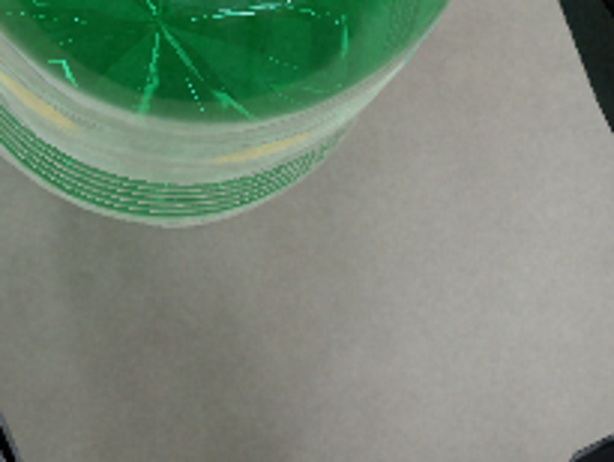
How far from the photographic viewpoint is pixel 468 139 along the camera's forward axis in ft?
1.295

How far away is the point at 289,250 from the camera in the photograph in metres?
0.391

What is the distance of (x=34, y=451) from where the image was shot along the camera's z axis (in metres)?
0.384

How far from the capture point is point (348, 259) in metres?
0.391

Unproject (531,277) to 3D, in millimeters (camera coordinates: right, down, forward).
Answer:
(31, 6, 394)

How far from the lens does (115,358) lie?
38.6 cm

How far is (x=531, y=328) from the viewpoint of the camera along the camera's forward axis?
1.289ft

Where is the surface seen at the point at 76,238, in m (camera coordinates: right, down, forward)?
(-0.031, 0.001, 0.388)

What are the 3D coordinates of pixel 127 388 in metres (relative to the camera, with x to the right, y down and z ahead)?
(-0.024, 0.021, 0.386)

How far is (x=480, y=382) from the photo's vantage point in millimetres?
391

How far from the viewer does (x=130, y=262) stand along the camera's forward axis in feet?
1.273

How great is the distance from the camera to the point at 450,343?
15.41 inches
